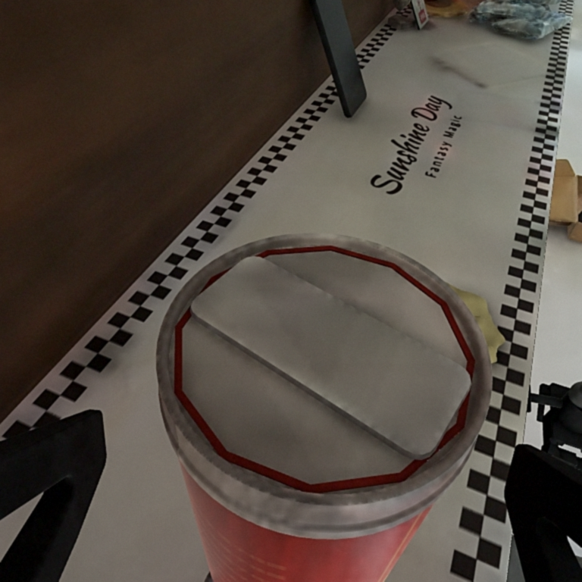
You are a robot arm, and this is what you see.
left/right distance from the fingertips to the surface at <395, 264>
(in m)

0.020 m right

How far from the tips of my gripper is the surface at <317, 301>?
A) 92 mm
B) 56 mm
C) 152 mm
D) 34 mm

D

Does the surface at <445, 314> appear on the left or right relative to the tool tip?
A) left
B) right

B

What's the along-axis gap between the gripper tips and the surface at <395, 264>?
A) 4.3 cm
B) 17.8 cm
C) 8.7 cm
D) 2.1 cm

D

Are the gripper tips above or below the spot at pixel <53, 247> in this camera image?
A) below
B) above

A

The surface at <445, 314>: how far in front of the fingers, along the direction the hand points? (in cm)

0.8 cm

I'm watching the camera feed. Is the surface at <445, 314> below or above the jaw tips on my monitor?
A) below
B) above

B

